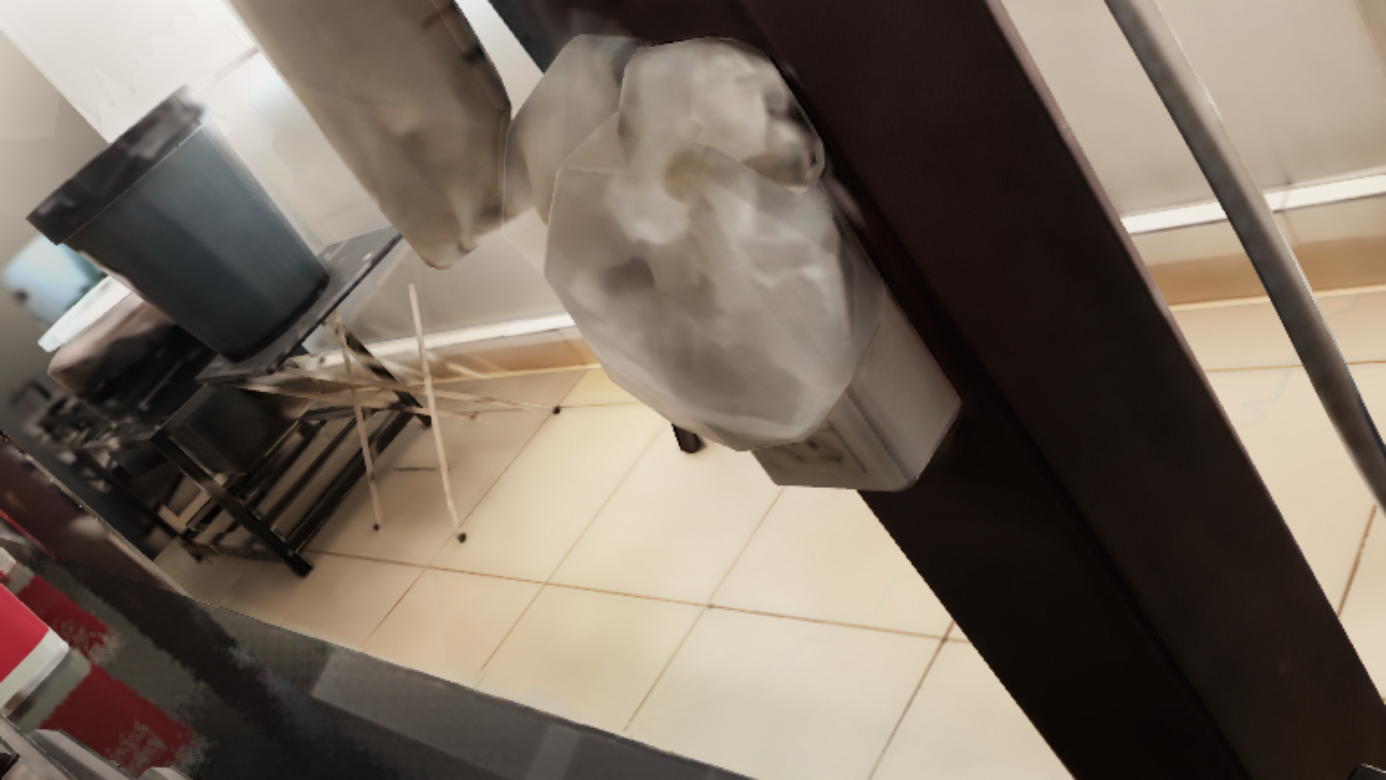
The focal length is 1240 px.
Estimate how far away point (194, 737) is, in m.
1.545
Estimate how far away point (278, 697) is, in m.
1.486
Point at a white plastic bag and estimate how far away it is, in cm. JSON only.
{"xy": [628, 210], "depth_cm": 34.7}
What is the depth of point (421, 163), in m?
0.426
